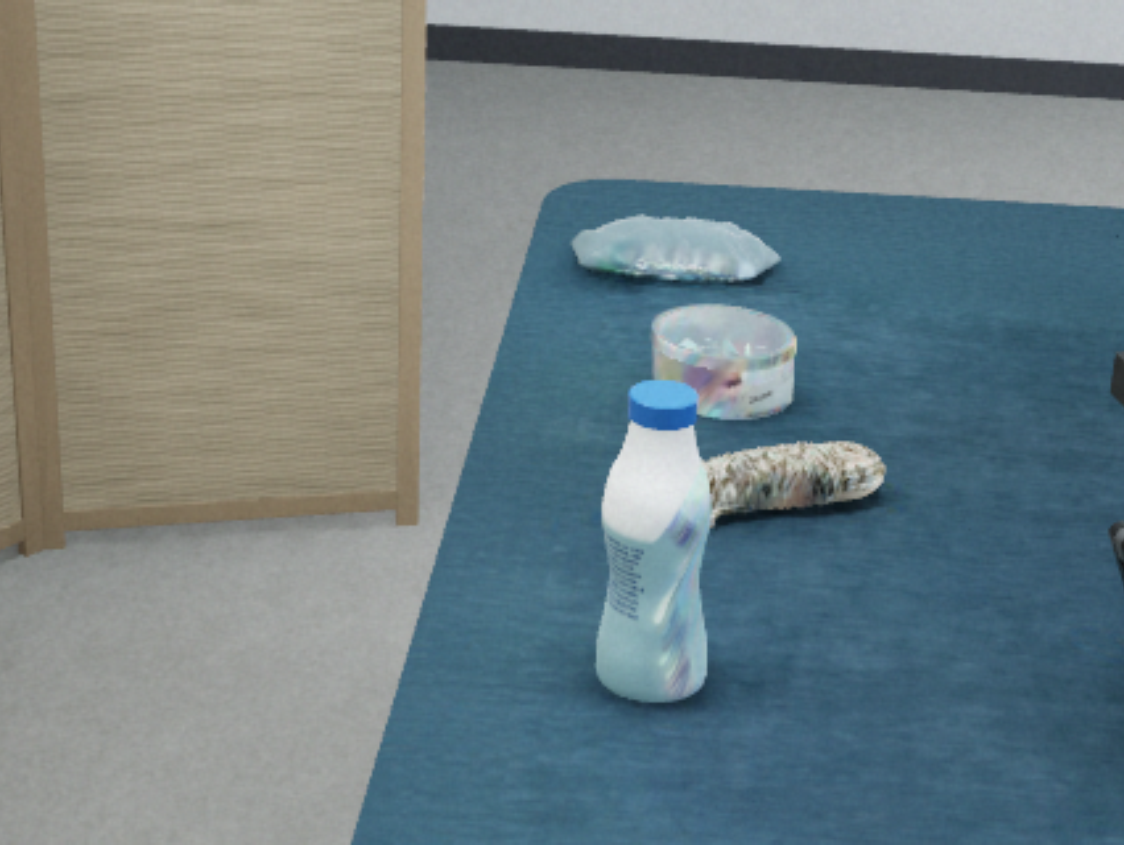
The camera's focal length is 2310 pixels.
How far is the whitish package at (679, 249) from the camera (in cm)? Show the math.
Real size ≈ 17.8 cm
Edges: (574, 240), (780, 258)
Apparent size = sqrt((780 - 574)^2 + (258 - 240)^2) = 207 px
Depth = focal length * real size / apparent size = 2310 * 17.8 / 207 = 198.6 cm
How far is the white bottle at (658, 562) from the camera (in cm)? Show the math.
Real size ≈ 5.2 cm
Edges: (610, 561), (701, 564)
Apparent size = sqrt((701 - 610)^2 + (564 - 561)^2) = 91 px
Depth = focal length * real size / apparent size = 2310 * 5.2 / 91 = 132.0 cm
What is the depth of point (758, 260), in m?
1.974
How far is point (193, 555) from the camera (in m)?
3.020
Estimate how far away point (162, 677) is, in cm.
274.2
